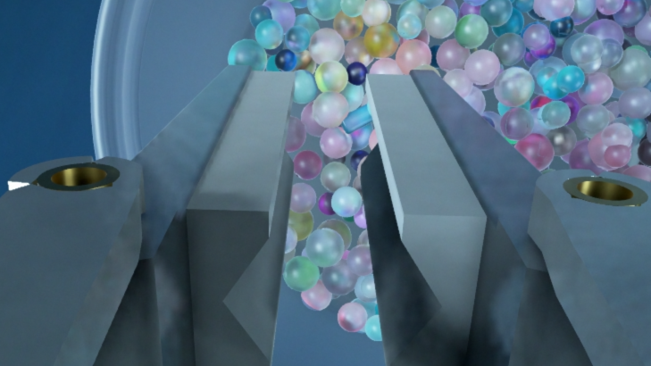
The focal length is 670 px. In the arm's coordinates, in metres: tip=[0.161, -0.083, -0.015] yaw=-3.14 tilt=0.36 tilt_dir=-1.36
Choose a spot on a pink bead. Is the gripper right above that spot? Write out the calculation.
Pink bead: at (598, 150)
Where the gripper would land: (341, 144)
Gap right in the picture ≈ 0.061 m
Gap up in the picture ≈ 0.000 m
Picture right, in the arm's axes = (cos(yaw), sin(yaw)) = (cos(-3.14), sin(-3.14)) = (-1.000, -0.002)
Picture up, in the arm's axes = (-sin(yaw), cos(yaw)) = (0.002, -1.000)
Move = gap right × picture right + gap up × picture up = 0.061 × (-1.000, -0.002) + 0.000 × (0.002, -1.000) = (-0.061, 0.000) m
New position = tip + move = (0.161, -0.083) + (-0.061, 0.000) = (0.100, -0.083) m
Length of the move = √((-0.061)² + 0.000²) = 0.061 m
Lined up (within 0.02 m)? 0.061 ≥ 0.02, so no
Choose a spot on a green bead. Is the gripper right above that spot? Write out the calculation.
Green bead: at (468, 32)
Where the gripper would land: (341, 144)
Gap right in the picture ≈ 0.030 m
Gap up in the picture ≈ 0.028 m
Picture right, in the arm's axes = (cos(yaw), sin(yaw)) = (cos(-3.14), sin(-3.14)) = (-1.000, -0.002)
Picture up, in the arm's axes = (-sin(yaw), cos(yaw)) = (0.002, -1.000)
Move = gap right × picture right + gap up × picture up = 0.030 × (-1.000, -0.002) + 0.028 × (0.002, -1.000) = (-0.030, -0.028) m
New position = tip + move = (0.161, -0.083) + (-0.030, -0.028) = (0.131, -0.111) m
Length of the move = √((-0.030)² + (-0.028)²) = 0.041 m
Lined up (within 0.02 m)? 0.041 ≥ 0.02, so no
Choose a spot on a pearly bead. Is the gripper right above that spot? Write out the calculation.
Pearly bead: at (521, 89)
Where the gripper would land: (341, 144)
Gap right in the picture ≈ 0.044 m
Gap up in the picture ≈ 0.015 m
Picture right, in the arm's axes = (cos(yaw), sin(yaw)) = (cos(-3.14), sin(-3.14)) = (-1.000, -0.002)
Picture up, in the arm's axes = (-sin(yaw), cos(yaw)) = (0.002, -1.000)
Move = gap right × picture right + gap up × picture up = 0.044 × (-1.000, -0.002) + 0.015 × (0.002, -1.000) = (-0.044, -0.015) m
New position = tip + move = (0.161, -0.083) + (-0.044, -0.015) = (0.117, -0.098) m
Length of the move = √((-0.044)² + (-0.015)²) = 0.046 m
Lined up (within 0.02 m)? 0.046 ≥ 0.02, so no
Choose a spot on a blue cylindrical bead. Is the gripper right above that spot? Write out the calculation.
Blue cylindrical bead: at (363, 112)
Where the gripper would land: (341, 144)
Gap right in the picture ≈ 0.005 m
Gap up in the picture ≈ 0.009 m
Picture right, in the arm's axes = (cos(yaw), sin(yaw)) = (cos(-3.14), sin(-3.14)) = (-1.000, -0.002)
Picture up, in the arm's axes = (-sin(yaw), cos(yaw)) = (0.002, -1.000)
Move = gap right × picture right + gap up × picture up = 0.005 × (-1.000, -0.002) + 0.009 × (0.002, -1.000) = (-0.005, -0.009) m
New position = tip + move = (0.161, -0.083) + (-0.005, -0.009) = (0.156, -0.092) m
Length of the move = √((-0.005)² + (-0.009)²) = 0.010 m
Lined up (within 0.02 m)? 0.010 < 0.02, so yes
